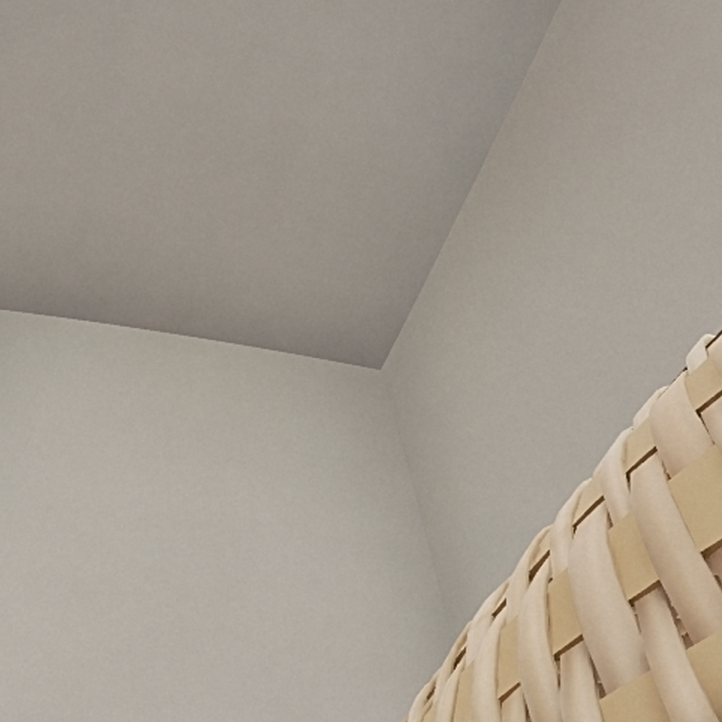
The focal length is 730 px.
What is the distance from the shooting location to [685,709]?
0.110 feet

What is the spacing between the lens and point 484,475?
6.493ft

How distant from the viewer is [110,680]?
1.476 metres

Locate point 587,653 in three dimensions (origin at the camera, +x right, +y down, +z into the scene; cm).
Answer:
(1.6, 1.9, 4.5)

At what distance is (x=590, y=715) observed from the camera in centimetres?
3.9

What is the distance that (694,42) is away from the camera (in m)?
1.418

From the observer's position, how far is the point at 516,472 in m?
1.841

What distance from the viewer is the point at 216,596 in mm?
1767

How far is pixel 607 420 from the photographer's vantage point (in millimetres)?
1550

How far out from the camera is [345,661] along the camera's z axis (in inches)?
69.58

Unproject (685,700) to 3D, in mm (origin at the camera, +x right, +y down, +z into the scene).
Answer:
(18, 17, 34)

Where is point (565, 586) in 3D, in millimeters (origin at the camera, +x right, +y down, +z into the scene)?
(16, 17, 53)
